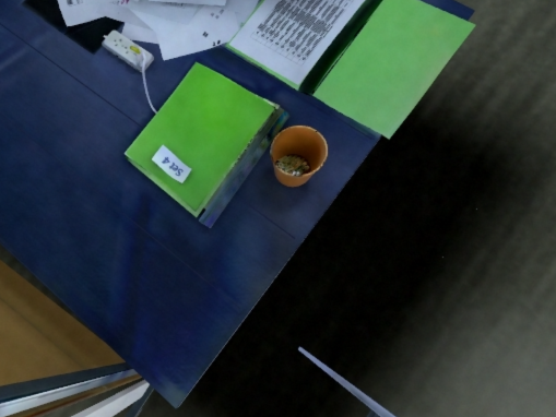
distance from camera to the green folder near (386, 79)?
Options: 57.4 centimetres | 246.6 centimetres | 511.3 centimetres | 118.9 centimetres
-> 118.9 centimetres
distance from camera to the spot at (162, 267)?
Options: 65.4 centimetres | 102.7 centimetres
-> 102.7 centimetres
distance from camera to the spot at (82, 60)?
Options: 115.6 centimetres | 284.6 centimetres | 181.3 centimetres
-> 115.6 centimetres
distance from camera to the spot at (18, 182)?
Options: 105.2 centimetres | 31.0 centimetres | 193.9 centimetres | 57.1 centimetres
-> 105.2 centimetres
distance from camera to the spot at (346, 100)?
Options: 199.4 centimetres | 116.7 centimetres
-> 116.7 centimetres
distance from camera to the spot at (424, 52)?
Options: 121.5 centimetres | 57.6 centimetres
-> 121.5 centimetres
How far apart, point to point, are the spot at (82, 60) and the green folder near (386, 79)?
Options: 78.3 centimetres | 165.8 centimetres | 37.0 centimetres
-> 78.3 centimetres
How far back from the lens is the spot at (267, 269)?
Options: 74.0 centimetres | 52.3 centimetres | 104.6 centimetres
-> 104.6 centimetres
